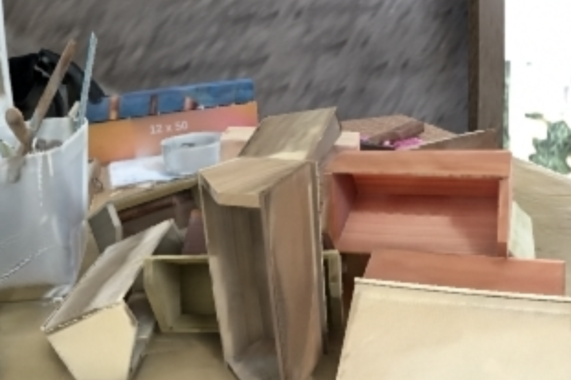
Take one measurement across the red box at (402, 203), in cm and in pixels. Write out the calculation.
Actual span ≈ 12.2 cm
Edges: (323, 203), (511, 203)
Span in the image = 511 - 323 = 188 px
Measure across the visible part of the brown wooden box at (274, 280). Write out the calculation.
Actual span ≈ 6.2 cm
Edges: (213, 287), (322, 276)
Span in the image = √((322 - 213)² + (287 - 276)²) = 110 px
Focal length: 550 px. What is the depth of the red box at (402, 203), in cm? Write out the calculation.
Distance from the camera = focal length × actual span / span in the image = 550 × 12.2 / 188 = 35.7 cm
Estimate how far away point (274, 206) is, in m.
0.248
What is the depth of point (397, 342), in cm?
27.6
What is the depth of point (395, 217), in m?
0.389
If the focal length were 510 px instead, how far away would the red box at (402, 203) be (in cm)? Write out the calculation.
Distance from the camera = focal length × actual span / span in the image = 510 × 12.2 / 188 = 33.1 cm
